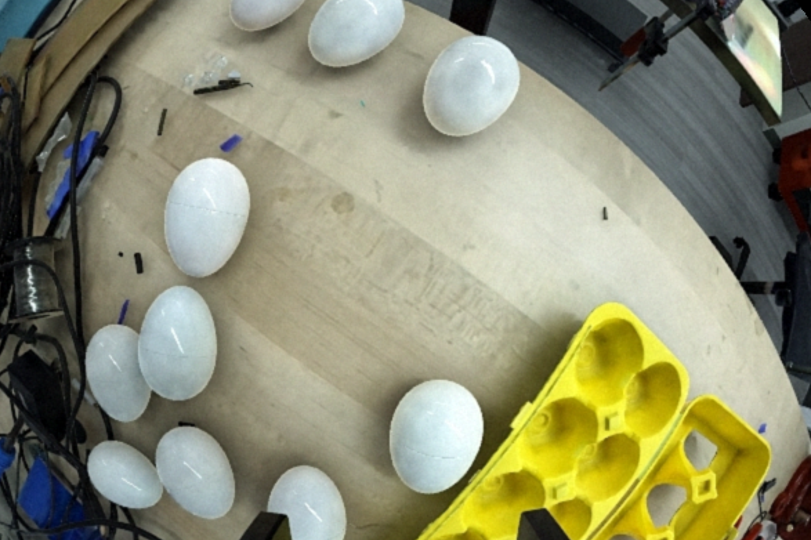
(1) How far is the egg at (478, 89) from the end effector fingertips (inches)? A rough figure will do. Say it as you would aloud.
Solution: seven inches
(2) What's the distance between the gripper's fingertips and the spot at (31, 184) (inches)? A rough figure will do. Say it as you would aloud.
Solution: sixteen inches
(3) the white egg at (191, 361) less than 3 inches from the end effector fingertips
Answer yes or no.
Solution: no
